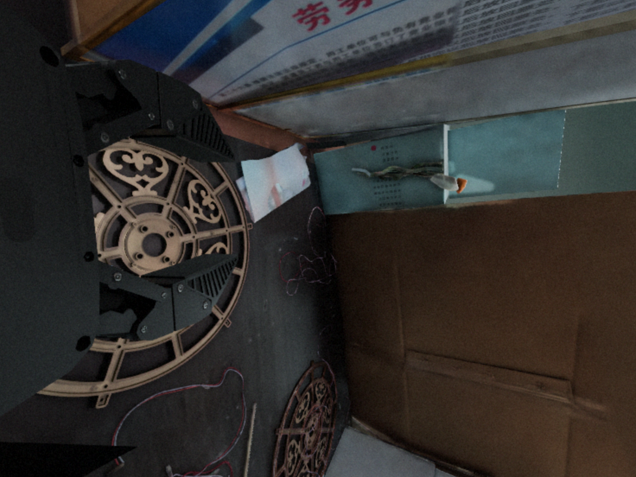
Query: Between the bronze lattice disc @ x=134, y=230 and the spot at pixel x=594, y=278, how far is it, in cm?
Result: My estimate is 60.9 cm.
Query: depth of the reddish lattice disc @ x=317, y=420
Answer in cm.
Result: Somewhere near 53.5 cm.
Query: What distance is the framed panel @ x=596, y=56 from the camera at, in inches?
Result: The framed panel @ x=596, y=56 sits about 8.9 in away.
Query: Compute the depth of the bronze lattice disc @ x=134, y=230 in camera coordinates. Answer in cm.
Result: The bronze lattice disc @ x=134, y=230 sits about 24.2 cm away.
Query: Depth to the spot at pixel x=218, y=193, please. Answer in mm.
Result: 331 mm from the camera.
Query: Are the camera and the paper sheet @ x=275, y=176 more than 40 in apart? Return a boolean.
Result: False
